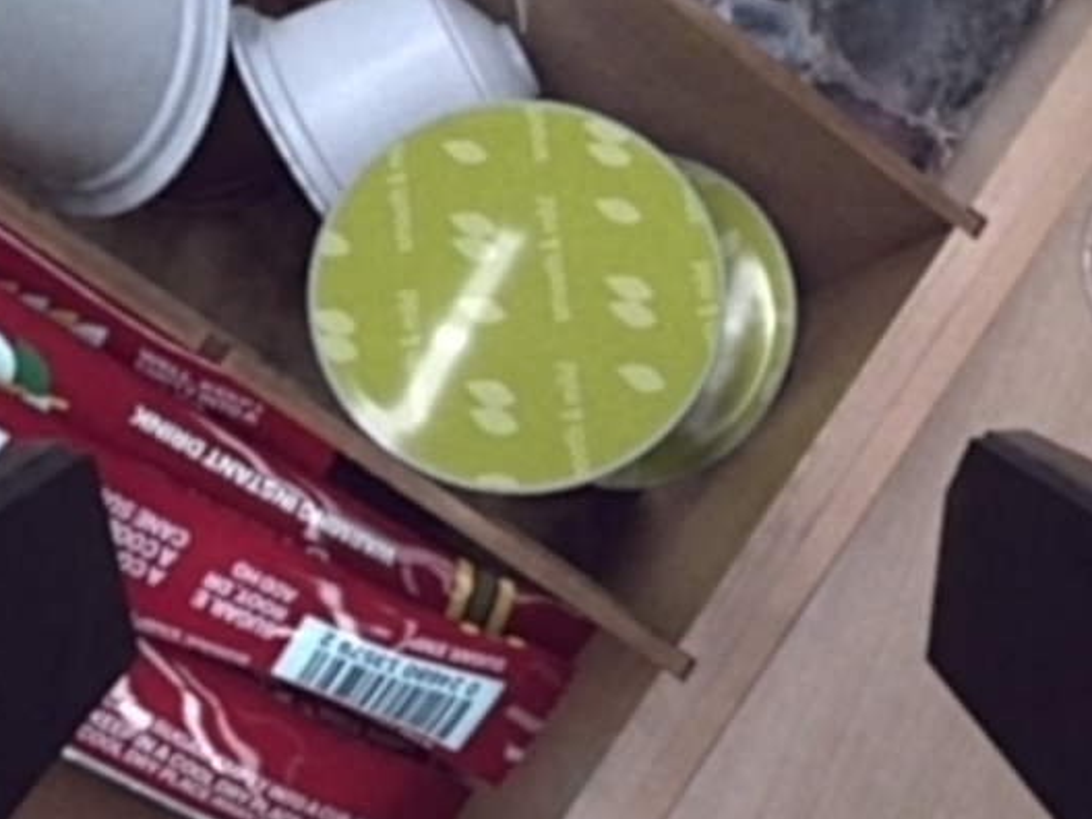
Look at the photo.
Q: What width must the gripper clear to close on the coffee capsule near (493, 373)? Measure in cm. Answer in JSON.
A: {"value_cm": 5.4}
